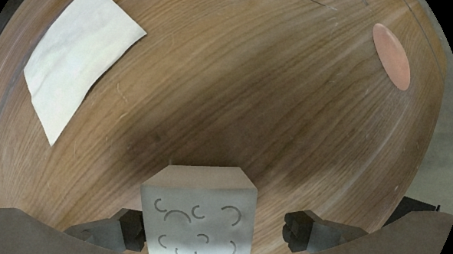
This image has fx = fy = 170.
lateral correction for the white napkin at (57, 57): Left
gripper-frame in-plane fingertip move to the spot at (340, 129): 11.1 cm right; 5.5 cm up
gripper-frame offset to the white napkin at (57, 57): 17.5 cm left; 13.6 cm up; 3.9 cm forward
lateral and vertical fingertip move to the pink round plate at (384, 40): 21.0 cm right; 17.1 cm up
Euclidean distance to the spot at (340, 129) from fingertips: 13.0 cm
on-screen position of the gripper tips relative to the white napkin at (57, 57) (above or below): Below
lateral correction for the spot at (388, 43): Right
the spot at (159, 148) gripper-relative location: 4.2 cm left; 3.9 cm up; 3.9 cm forward
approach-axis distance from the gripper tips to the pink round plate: 3.3 cm
